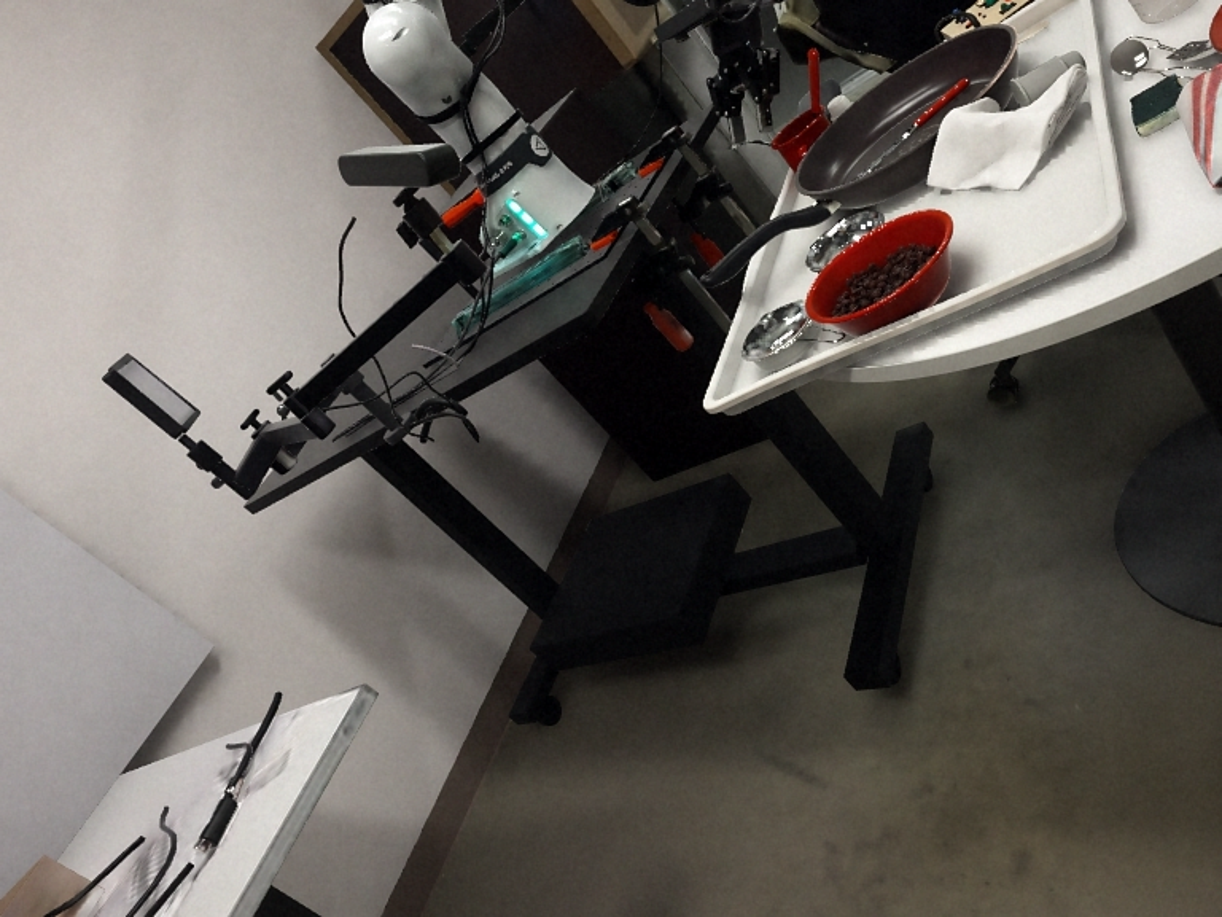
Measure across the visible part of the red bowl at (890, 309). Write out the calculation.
True size ≈ 15.1 cm
Opposite edges: (808, 315), (949, 244)
Apparent size = √((949 − 808)² + (315 − 244)²) = 158 px
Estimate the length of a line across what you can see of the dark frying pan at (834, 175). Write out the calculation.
True size ≈ 48.4 cm
Opposite edges: (716, 286), (1017, 35)
Apparent size = √((1017 − 716)² + (286 − 35)²) = 392 px
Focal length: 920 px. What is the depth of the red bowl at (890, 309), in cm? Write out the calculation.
Depth = focal length × true size / apparent size = 920 × 15.1 / 158 = 87.9 cm
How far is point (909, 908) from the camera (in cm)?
129.6
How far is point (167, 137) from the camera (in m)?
2.141
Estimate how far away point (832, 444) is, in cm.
161.9
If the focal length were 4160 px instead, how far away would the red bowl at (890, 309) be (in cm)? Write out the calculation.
Depth = focal length × true size / apparent size = 4160 × 15.1 / 158 = 397.6 cm
